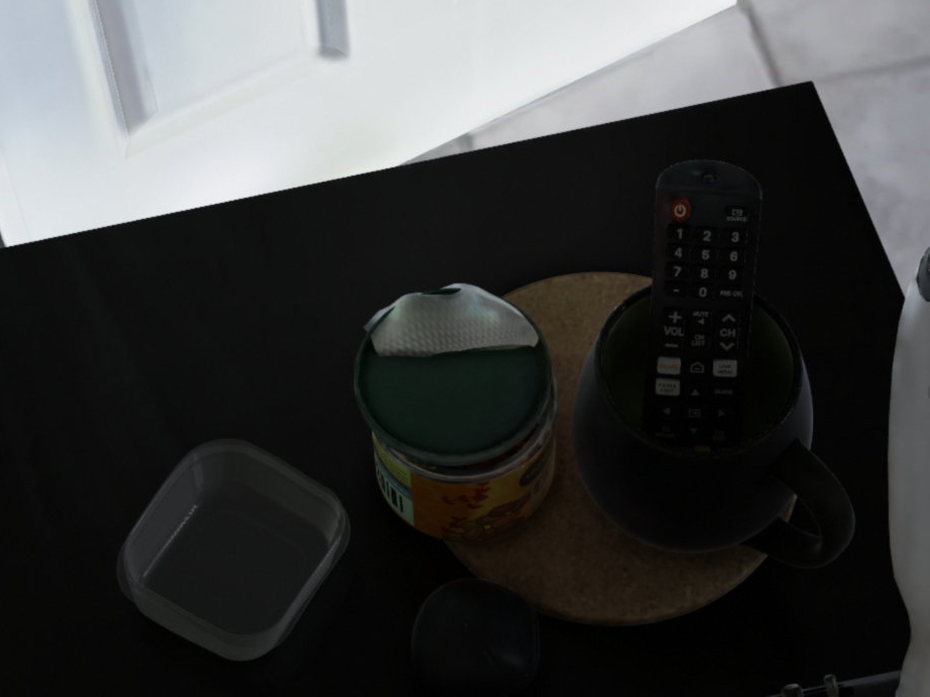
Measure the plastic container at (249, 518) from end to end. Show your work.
Actual size ≈ 9.3 cm
Opposite edges: (175, 633), (288, 464)
Size in pixels = √((288 − 175)² + (633 − 464)²) = 203 px
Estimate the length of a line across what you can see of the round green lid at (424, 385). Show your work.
Actual size ≈ 8.8 cm
Opposite edges: (355, 394), (551, 370)
Size in pixels = √((551 − 355)² + (394 − 370)²) = 197 px
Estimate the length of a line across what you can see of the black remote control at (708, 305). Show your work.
Actual size ≈ 4.3 cm
Opposite edges: (650, 302), (752, 308)
Size in pixels = √((752 − 650)² + (308 − 302)²) = 102 px
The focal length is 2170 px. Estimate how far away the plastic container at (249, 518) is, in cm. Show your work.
Distance = focal length × actual size / size in pixels = 2170 × 9.3 / 203 = 99.4 cm
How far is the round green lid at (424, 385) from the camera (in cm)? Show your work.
Distance = focal length × actual size / size in pixels = 2170 × 8.8 / 197 = 96.9 cm
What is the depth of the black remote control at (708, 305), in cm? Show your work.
Distance = focal length × actual size / size in pixels = 2170 × 4.3 / 102 = 91.5 cm
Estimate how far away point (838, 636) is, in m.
0.971
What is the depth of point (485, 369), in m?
0.973
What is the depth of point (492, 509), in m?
0.971
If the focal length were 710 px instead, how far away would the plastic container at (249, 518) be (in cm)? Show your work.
Distance = focal length × actual size / size in pixels = 710 × 9.3 / 203 = 32.5 cm
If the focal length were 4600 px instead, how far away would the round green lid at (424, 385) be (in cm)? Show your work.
Distance = focal length × actual size / size in pixels = 4600 × 8.8 / 197 = 205.5 cm
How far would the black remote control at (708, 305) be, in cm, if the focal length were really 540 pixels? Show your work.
Distance = focal length × actual size / size in pixels = 540 × 4.3 / 102 = 22.8 cm
